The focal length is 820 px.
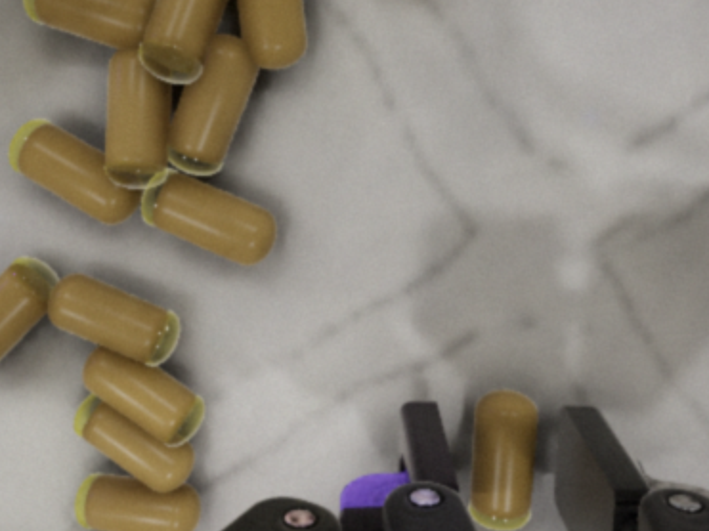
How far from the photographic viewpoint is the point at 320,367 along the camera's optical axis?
17.2cm

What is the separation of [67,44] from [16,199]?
34 mm

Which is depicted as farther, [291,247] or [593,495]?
[291,247]

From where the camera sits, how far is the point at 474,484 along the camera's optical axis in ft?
0.54

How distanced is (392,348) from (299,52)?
61 millimetres

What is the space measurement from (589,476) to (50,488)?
11.7 cm

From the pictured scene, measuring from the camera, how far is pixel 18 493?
0.18m

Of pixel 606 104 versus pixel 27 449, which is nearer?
pixel 606 104

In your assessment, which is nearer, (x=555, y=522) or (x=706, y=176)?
(x=706, y=176)

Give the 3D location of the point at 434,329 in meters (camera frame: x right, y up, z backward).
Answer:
(0.016, -0.013, -0.166)

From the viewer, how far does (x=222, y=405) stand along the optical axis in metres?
0.18

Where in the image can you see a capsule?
(125,321)

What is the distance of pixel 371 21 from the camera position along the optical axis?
0.16 m

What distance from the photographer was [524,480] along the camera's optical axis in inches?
6.32

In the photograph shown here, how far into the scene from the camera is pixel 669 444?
0.17 m

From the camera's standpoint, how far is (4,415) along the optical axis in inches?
6.97

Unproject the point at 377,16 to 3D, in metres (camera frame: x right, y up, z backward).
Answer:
(0.004, 0.048, -0.159)

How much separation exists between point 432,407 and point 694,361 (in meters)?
0.05
